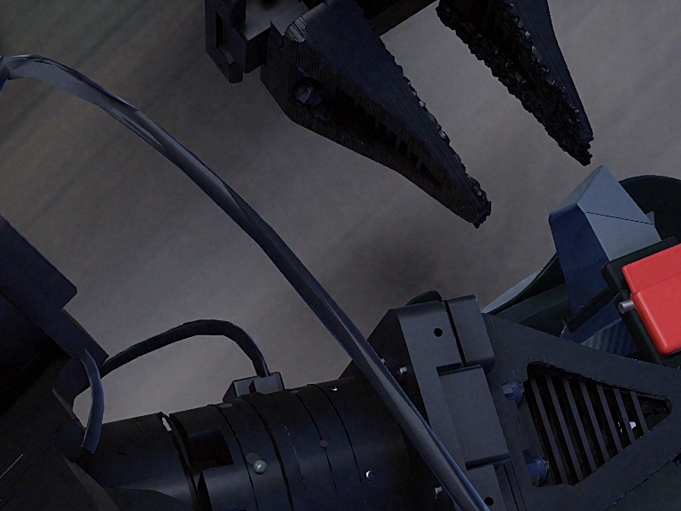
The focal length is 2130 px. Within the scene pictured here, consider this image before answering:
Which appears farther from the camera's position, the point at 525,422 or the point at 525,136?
the point at 525,136

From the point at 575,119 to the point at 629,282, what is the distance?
0.184ft

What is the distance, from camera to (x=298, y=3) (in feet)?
2.085

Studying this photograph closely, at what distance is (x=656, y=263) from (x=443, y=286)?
25.7 cm

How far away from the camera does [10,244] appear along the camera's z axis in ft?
1.673

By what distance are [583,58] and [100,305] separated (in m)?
0.222

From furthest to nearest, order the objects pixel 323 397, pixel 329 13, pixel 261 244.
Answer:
pixel 329 13 → pixel 323 397 → pixel 261 244

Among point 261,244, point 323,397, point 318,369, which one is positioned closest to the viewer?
point 261,244

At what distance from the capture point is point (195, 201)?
2.877 ft

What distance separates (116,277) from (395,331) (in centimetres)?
34.9

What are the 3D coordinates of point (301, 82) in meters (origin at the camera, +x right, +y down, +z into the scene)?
(-0.012, -0.053, 0.649)

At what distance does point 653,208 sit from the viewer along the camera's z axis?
0.794 metres

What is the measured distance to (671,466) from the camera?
0.810m

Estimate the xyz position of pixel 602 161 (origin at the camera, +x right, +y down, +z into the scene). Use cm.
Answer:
(10.7, -3.8, 86.5)

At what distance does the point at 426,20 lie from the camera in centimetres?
88.4

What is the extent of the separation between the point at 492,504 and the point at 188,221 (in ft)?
1.222

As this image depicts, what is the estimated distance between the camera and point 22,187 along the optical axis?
88.5 cm

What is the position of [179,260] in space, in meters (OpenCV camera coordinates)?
(-0.066, 0.002, 0.873)

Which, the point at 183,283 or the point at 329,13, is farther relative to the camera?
the point at 183,283

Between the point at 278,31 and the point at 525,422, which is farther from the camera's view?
the point at 278,31

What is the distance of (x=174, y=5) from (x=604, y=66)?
0.182 meters

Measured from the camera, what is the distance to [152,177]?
88.1 cm

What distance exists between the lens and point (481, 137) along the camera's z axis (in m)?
0.872
